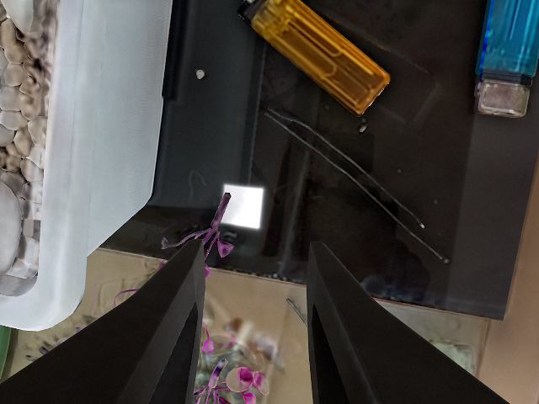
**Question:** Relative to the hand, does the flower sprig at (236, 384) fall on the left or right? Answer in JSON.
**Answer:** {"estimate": "left"}

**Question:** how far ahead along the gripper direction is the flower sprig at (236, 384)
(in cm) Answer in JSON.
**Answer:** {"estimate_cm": 5}

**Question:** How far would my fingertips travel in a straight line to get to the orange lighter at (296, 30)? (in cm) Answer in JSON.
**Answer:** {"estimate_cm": 15}

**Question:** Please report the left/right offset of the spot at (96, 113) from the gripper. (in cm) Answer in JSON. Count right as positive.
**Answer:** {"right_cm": -5}

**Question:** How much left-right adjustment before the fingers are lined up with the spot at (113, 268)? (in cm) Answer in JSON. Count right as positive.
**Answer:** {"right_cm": -8}

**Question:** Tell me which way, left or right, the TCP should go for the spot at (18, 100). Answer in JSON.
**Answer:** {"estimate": "left"}

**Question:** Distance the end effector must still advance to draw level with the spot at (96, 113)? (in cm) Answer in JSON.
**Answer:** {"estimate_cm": 4}

